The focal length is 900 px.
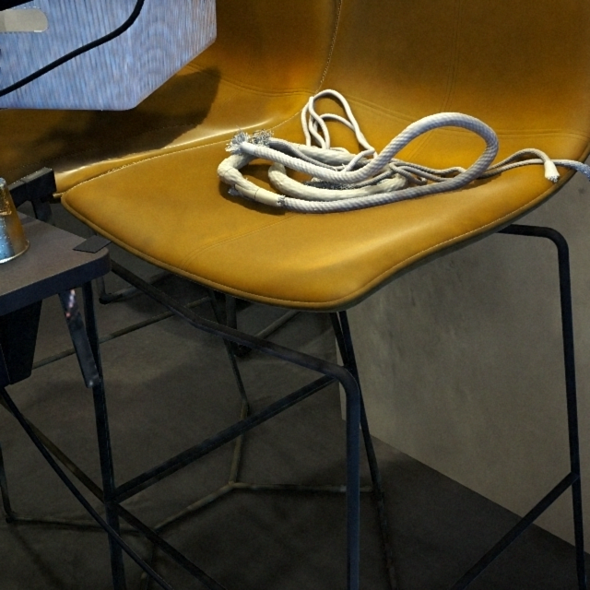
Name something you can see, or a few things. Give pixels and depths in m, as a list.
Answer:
- tan chair (271, 253): 0.855 m
- white cord (551, 171): 0.924 m
- thick braided rope (337, 206): 0.952 m
- white rope (355, 127): 1.140 m

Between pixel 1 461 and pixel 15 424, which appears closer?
pixel 1 461

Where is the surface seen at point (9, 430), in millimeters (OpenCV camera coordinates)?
(-609, 288, 1921)

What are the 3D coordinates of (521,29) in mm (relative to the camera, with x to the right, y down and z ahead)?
(253, -297, 1005)

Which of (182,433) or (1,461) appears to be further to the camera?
(182,433)

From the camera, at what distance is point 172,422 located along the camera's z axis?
6.194 ft

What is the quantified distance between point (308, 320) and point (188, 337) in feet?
0.98

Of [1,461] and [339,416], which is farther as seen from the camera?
[339,416]

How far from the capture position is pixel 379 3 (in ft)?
3.74

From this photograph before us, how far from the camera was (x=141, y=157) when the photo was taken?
109.2 cm

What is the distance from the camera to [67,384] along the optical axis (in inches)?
81.42

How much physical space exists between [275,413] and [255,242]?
1.754 ft

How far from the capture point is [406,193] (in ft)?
3.14

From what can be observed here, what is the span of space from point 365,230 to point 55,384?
1.37 metres

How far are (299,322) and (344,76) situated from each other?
110.9 cm

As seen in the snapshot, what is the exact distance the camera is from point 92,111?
141.7 centimetres

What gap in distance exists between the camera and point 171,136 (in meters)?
1.28

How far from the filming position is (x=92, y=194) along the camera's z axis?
3.271ft
